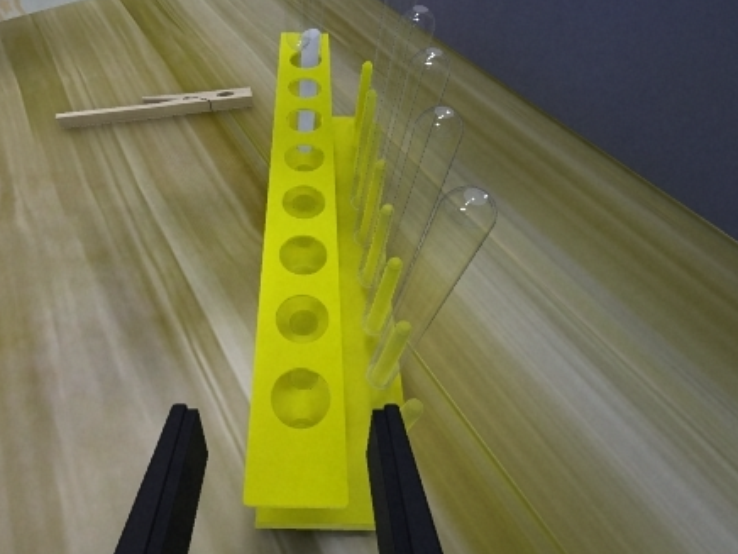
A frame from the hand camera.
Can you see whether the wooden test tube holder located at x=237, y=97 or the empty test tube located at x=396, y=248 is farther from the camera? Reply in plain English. I think the wooden test tube holder.
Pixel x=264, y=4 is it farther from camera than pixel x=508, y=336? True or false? true
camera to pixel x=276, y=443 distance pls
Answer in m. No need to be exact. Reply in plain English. Roughly 0.14 metres.
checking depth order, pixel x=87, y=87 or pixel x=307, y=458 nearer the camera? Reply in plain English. Pixel x=307, y=458 is closest.
